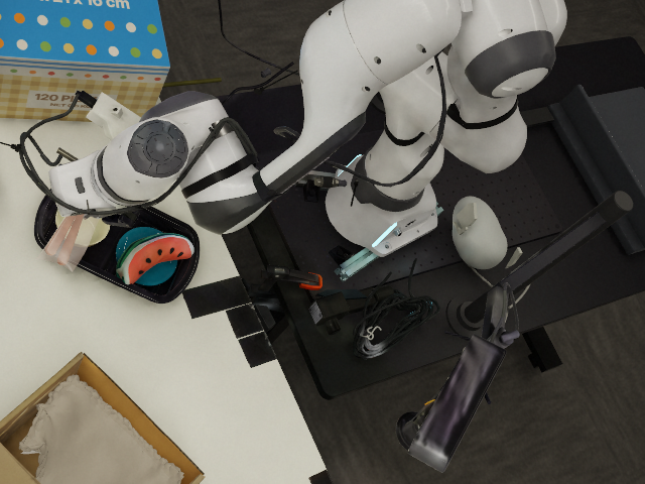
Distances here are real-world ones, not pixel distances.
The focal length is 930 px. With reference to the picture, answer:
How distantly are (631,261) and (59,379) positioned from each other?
124.1 cm

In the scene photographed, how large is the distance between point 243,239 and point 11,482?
138.7cm

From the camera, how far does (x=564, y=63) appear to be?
7.112 feet

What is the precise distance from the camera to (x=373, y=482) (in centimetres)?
229.4

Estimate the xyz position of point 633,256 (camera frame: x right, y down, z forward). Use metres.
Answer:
(0.652, 0.031, 1.959)

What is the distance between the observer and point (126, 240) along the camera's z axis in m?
1.450

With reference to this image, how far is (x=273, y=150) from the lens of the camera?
5.596 ft

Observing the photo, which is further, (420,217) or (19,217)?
(420,217)

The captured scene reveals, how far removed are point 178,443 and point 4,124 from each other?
1.916 feet

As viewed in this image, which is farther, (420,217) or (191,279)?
(420,217)

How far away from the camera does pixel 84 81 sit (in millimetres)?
1436

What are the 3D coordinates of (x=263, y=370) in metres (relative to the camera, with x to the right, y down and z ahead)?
(-0.093, 0.203, 1.456)

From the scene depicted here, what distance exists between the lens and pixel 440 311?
1701 millimetres

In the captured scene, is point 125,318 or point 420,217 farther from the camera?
point 420,217

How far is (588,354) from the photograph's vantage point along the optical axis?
275.2cm

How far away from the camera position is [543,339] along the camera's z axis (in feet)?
8.544

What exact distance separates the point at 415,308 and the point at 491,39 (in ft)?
2.309

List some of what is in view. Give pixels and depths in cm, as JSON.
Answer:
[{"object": "white rounded gadget", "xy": [487, 238], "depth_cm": 168.1}, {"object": "plush watermelon slice", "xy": [142, 260], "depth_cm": 140.4}]
